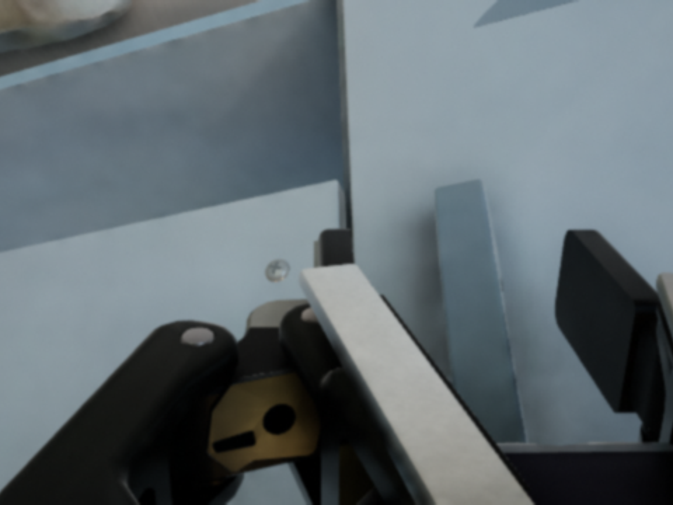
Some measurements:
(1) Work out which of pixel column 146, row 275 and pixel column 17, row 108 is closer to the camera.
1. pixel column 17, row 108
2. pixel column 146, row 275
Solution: 2. pixel column 146, row 275
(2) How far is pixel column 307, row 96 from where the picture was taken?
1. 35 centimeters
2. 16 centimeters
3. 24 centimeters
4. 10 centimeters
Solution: 1. 35 centimeters
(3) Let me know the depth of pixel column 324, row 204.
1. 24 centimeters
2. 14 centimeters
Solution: 1. 24 centimeters
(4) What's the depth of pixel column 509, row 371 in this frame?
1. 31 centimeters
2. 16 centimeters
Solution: 2. 16 centimeters
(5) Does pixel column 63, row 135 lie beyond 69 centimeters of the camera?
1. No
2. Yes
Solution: 1. No
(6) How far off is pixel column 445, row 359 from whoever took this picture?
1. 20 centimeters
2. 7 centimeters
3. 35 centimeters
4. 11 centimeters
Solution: 1. 20 centimeters
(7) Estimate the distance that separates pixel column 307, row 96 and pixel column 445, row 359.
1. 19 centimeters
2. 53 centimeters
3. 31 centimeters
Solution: 1. 19 centimeters
